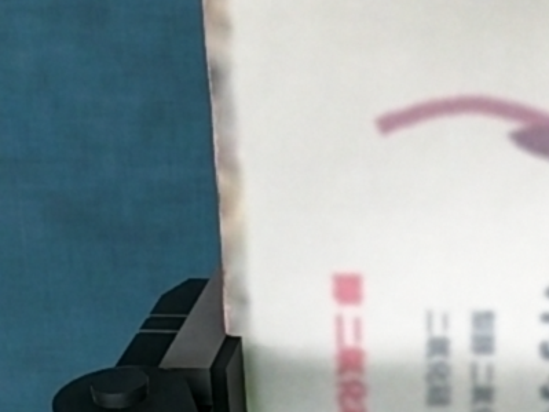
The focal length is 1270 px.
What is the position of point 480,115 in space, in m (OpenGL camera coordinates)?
(0.019, 0.009, -0.118)

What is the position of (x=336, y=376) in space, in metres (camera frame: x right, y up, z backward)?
(0.006, -0.017, -0.130)

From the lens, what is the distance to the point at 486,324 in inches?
4.94

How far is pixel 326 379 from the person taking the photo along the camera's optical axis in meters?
0.130

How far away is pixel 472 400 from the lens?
0.129m

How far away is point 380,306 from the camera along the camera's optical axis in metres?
0.126

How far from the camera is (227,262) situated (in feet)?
0.416

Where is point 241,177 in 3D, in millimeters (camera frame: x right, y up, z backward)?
(-3, 3, -124)

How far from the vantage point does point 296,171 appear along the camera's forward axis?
0.123 m

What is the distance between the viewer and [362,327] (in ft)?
0.418

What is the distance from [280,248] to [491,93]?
0.026 m

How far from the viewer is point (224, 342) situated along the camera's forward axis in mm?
128

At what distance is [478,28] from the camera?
0.380ft
